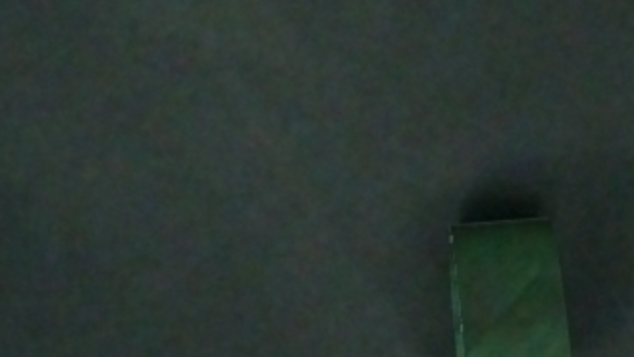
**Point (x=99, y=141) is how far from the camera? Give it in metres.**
0.295 metres

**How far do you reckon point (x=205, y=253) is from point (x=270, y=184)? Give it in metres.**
0.022 metres

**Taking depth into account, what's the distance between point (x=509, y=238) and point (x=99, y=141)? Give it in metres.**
0.080 metres

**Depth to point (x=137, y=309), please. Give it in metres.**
0.316 metres

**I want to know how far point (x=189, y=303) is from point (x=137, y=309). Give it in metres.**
0.011 metres

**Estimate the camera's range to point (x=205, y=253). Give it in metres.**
0.307 metres

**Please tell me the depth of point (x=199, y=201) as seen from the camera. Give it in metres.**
0.301 metres

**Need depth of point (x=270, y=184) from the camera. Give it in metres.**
0.298 metres

